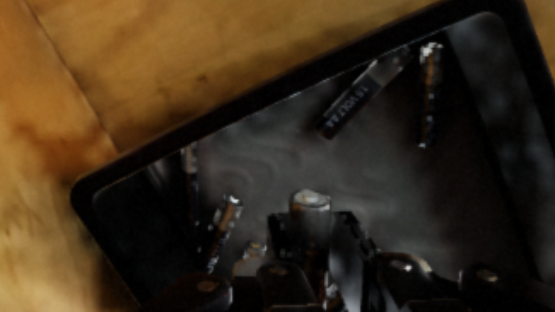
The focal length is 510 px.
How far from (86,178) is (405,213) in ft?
0.474

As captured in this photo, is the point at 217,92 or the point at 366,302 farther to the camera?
the point at 217,92

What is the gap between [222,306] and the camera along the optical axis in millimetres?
115

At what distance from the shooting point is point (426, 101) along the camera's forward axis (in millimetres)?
216

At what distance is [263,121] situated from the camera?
8.93 inches

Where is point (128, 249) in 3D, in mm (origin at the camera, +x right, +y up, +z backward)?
(-61, -38, -204)

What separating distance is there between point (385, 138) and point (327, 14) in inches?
2.37

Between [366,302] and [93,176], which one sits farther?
[93,176]

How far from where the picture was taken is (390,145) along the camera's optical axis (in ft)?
0.757

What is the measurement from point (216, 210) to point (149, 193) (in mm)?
33

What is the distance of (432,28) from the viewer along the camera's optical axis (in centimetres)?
16.5

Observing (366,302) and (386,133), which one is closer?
(366,302)

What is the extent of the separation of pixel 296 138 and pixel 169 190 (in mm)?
65

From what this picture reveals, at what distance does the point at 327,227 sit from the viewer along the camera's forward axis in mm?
162

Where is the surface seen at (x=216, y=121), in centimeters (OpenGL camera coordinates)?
(-2.2, 1.2, -17.7)

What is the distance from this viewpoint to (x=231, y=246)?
0.251 meters

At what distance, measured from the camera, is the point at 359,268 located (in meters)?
0.139
